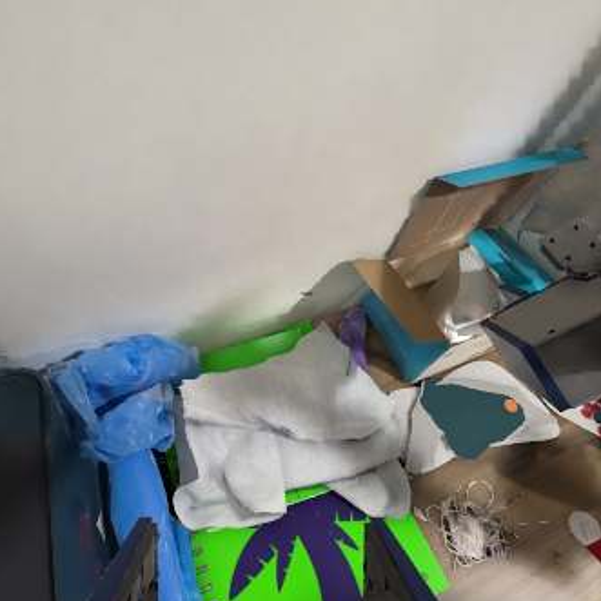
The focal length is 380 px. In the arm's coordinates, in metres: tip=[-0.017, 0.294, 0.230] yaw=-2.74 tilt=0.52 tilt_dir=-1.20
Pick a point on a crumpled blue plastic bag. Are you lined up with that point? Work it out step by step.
Crumpled blue plastic bag: pixel (113, 396)
Spot straight below the gripper: (250, 529)
Gap right in the image ≈ -0.122 m
Gap up in the image ≈ 0.103 m
Image right, in the arm's axes = (cos(yaw), sin(yaw)) = (cos(-2.74), sin(-2.74)) = (-0.920, -0.391)
Image up, in the arm's axes = (-sin(yaw), cos(yaw)) = (0.391, -0.920)
Move = gap right × image right + gap up × image up = -0.122 × (-0.920, -0.391) + 0.103 × (0.391, -0.920) = (0.153, -0.047) m
Target = tip + move = (-0.017, 0.294) + (0.153, -0.047) = (0.136, 0.247) m
Length of the move = √(0.153² + (-0.047)²) = 0.160 m
Lined up (within 0.02 m)? 0.160 ≥ 0.02, so no
